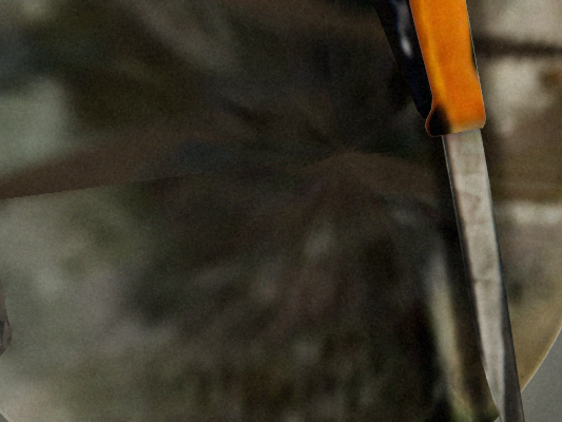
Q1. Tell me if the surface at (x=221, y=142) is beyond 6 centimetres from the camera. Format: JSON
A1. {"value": true}

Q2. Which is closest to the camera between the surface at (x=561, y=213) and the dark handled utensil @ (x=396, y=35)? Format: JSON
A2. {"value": "dark handled utensil @ (x=396, y=35)"}

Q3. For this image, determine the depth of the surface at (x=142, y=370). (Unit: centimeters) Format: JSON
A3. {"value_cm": 14.2}

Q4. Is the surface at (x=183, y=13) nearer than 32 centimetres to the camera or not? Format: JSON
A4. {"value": true}

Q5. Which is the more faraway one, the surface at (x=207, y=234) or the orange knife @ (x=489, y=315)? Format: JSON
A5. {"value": "orange knife @ (x=489, y=315)"}

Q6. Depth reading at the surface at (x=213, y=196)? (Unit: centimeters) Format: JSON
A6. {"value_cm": 14.8}

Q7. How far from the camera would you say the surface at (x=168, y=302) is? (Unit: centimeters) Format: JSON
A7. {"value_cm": 14.4}

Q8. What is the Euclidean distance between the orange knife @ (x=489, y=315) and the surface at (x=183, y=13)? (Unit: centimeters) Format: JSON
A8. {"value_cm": 12.4}

